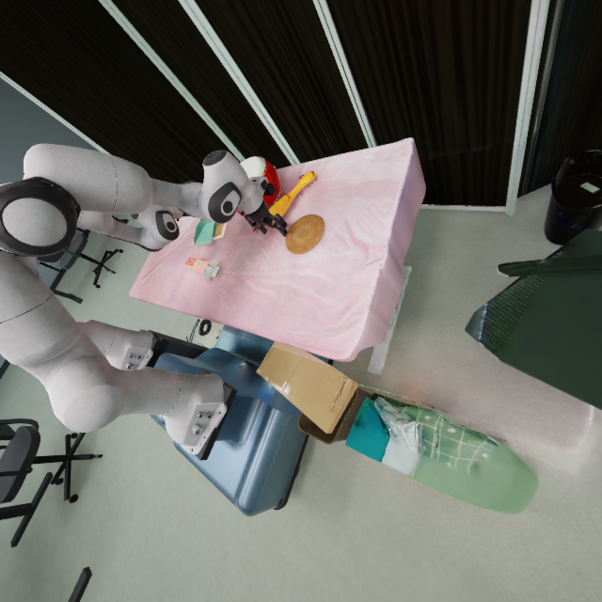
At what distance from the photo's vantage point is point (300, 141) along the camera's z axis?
4.896 feet

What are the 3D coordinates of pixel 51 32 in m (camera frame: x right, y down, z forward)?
(-1.123, -1.208, 1.182)

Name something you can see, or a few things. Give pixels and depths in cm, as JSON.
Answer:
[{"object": "green dustpan", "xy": [204, 228], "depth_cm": 123.9}, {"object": "toothpaste box", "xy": [191, 265], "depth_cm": 112.9}, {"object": "cardboard box", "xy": [294, 375], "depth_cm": 103.8}, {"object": "yellow rubber chicken", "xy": [281, 204], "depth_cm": 96.0}, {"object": "checked cloth", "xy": [444, 462], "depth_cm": 80.2}, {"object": "brown woven round coaster", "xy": [300, 235], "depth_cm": 89.0}]

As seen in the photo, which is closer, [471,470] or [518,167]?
[471,470]

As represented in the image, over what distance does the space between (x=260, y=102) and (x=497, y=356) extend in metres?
1.536

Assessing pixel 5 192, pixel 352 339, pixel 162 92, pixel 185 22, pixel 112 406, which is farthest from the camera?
pixel 162 92

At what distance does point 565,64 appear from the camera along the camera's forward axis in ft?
2.468

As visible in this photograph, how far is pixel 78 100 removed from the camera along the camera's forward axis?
130.7cm

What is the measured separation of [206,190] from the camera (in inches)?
26.63

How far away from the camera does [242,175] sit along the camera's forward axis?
713 millimetres

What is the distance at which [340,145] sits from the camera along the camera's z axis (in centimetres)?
137.0

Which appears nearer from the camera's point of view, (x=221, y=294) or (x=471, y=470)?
(x=471, y=470)

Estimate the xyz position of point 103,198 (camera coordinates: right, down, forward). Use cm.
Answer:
(-36.3, -19.0, 48.4)

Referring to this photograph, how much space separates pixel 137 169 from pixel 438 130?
1108 mm

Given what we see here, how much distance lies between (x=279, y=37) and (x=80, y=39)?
1.022 meters

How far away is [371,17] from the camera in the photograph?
819mm

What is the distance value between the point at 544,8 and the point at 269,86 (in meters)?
1.003

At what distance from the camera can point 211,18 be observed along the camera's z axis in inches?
42.30
